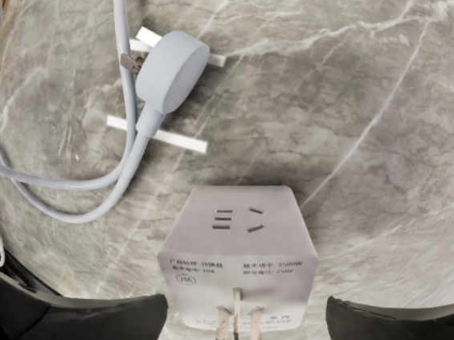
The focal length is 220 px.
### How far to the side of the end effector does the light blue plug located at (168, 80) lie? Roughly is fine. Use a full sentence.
The side offset from the fingertips to the light blue plug located at (168, 80) works out to 3 cm to the left.

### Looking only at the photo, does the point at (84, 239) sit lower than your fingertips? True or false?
False.

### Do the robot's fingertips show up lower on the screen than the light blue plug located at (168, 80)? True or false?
True.

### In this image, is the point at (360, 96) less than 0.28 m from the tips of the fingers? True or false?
True.

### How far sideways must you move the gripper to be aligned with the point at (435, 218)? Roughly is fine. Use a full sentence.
The left/right gap between the gripper fingers and the point at (435, 218) measures 16 cm to the right.

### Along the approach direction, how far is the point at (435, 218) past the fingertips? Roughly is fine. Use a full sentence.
Only counting the approach direction, the point at (435, 218) is forward of the fingertip plane by 5 cm.

